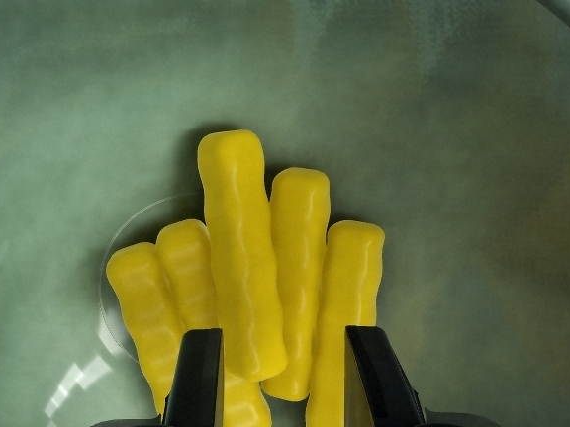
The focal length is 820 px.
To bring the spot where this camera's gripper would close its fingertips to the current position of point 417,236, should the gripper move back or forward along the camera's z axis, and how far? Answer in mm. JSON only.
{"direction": "forward", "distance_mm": 40}

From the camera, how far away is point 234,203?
0.544ft

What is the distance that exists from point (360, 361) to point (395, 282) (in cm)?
6.6

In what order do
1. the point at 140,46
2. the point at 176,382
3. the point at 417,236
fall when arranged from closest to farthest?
the point at 176,382 < the point at 140,46 < the point at 417,236

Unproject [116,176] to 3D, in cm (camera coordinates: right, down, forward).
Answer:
(-3.7, -0.8, 17.9)

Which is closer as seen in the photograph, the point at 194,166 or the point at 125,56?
the point at 125,56

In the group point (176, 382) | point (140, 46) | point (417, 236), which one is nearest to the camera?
point (176, 382)

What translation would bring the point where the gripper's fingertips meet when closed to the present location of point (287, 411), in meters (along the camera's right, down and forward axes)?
(0.000, 0.017, 0.057)

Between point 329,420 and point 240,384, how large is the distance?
2.1cm

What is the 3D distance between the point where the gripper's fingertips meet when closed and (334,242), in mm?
44

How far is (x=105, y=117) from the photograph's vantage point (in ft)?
0.555

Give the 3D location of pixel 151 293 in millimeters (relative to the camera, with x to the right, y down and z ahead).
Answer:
(-29, 17, 176)

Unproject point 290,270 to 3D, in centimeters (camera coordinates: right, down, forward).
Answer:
(0.1, 1.2, 17.5)

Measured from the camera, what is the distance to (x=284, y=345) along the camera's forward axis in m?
0.180

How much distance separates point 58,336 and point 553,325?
107 mm

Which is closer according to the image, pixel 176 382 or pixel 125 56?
pixel 176 382

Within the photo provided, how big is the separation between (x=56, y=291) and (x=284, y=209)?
0.186ft

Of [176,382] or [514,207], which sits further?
[514,207]

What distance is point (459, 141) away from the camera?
0.510 feet

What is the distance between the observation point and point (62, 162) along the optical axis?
0.173 metres

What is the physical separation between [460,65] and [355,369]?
0.172 ft

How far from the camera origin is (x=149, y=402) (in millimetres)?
195

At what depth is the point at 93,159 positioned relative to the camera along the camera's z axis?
0.175 metres

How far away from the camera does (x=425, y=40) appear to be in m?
0.134

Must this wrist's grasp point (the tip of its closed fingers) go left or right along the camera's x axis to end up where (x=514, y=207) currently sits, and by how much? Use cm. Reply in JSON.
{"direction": "right", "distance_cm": 4.3}

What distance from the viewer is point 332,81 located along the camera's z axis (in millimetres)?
161

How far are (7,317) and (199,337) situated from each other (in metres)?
0.069
